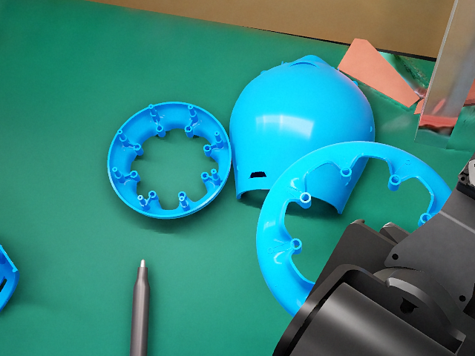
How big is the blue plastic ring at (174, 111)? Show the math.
Actual size ≈ 11.2 cm
Opposite edges: (107, 160), (231, 160)
Apparent size = 231 - 107 = 124 px
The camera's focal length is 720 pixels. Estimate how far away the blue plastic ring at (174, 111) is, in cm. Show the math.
Distance = focal length · actual size / apparent size = 720 · 11.2 / 124 = 65.0 cm
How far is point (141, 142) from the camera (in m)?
0.675
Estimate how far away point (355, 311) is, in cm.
30.6
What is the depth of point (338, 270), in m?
0.342
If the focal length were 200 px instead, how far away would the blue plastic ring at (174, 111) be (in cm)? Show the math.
Distance = focal length · actual size / apparent size = 200 · 11.2 / 124 = 18.1 cm
